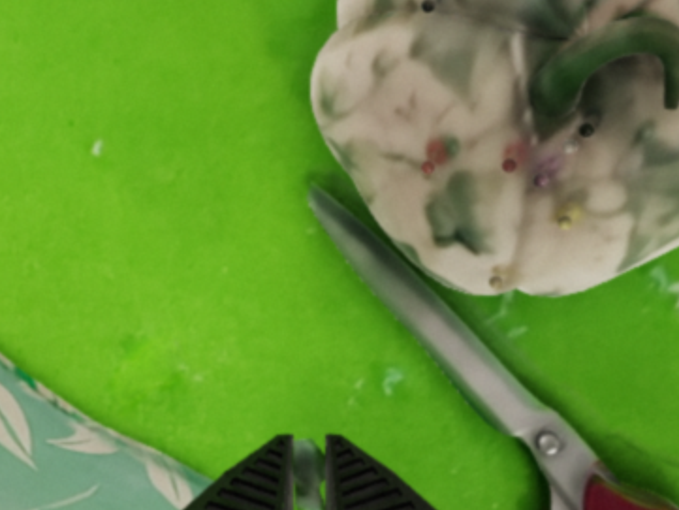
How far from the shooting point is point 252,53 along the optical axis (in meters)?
0.204

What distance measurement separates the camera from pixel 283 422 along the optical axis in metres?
0.220

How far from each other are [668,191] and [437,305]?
8.1 cm

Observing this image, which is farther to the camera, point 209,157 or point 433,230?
point 209,157

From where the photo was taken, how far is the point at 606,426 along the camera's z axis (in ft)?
0.726

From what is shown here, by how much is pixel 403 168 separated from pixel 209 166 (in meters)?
0.078

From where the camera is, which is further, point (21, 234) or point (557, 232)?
point (21, 234)

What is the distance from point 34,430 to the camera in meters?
0.215

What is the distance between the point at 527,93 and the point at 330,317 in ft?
0.335

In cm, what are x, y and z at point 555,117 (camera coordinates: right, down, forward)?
(5.4, -3.5, 15.3)

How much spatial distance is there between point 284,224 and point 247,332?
0.041 metres

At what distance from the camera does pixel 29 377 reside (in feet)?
0.704

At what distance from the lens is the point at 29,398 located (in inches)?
8.41

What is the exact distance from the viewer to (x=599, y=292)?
0.216 metres

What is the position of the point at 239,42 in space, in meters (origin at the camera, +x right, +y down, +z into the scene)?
(-0.034, -0.073, 0.203)

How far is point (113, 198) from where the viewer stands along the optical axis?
0.209 meters

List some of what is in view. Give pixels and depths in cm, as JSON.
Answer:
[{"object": "red-handled scissors", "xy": [473, 379], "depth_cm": 21.2}]
